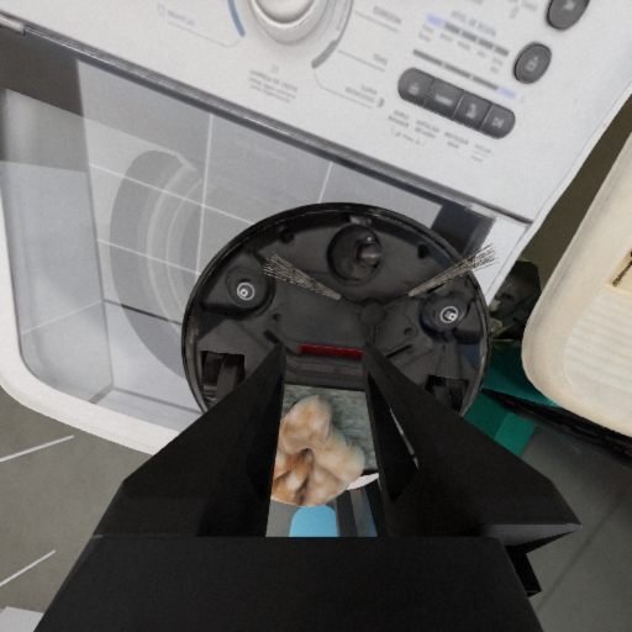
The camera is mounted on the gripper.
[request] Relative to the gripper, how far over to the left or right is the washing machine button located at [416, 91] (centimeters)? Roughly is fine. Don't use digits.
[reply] right: eight centimetres
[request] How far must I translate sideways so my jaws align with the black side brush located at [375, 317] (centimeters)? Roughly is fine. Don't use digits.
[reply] right: four centimetres
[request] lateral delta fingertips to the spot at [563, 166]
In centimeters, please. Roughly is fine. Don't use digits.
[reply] right: twenty-two centimetres
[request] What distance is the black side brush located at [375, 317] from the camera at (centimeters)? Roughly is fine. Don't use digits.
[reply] eighteen centimetres
